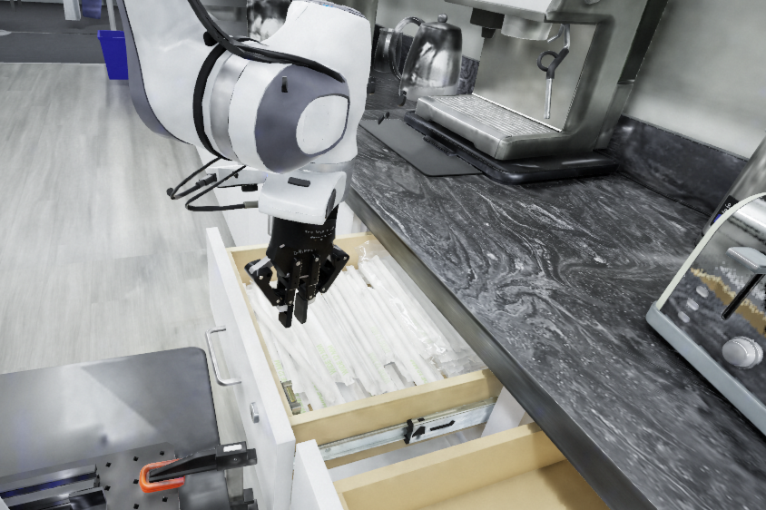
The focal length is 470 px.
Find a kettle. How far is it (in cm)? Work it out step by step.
Position in the image: (442, 62)
Endpoints: (388, 61), (461, 55)
Size in pixels = sqrt((461 - 388)^2 + (61 - 55)^2) = 73 px
True size: about 20.7 cm
Distance = focal length * true size / size in pixels = 470 * 20.7 / 73 = 133.3 cm
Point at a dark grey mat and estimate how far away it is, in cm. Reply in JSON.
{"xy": [419, 159], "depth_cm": 92.7}
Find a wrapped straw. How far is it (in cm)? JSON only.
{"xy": [302, 363], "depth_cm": 60.9}
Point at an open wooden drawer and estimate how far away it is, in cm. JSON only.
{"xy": [276, 407], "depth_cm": 46.8}
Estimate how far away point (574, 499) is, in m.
0.529
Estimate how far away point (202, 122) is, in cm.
37.0
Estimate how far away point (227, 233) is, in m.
2.313
